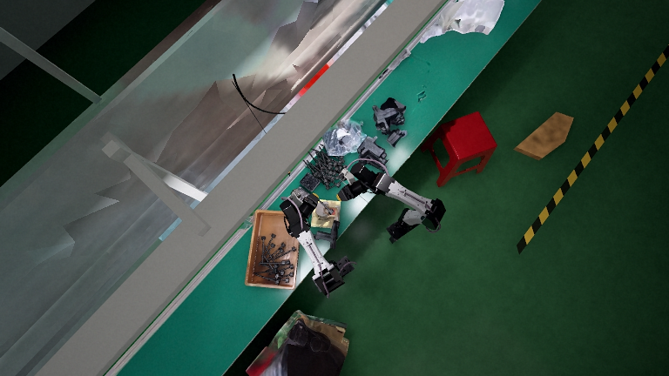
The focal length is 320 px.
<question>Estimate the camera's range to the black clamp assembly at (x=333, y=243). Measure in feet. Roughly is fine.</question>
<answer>5</answer>
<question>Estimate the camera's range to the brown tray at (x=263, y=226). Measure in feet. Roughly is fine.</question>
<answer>6</answer>
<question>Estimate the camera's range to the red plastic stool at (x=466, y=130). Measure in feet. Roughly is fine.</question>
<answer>7</answer>
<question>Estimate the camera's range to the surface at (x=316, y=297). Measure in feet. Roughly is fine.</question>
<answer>8</answer>
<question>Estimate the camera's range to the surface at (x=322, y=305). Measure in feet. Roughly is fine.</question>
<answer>7</answer>
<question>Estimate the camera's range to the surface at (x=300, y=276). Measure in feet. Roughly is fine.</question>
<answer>5</answer>
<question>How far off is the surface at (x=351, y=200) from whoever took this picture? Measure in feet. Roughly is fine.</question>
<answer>6</answer>
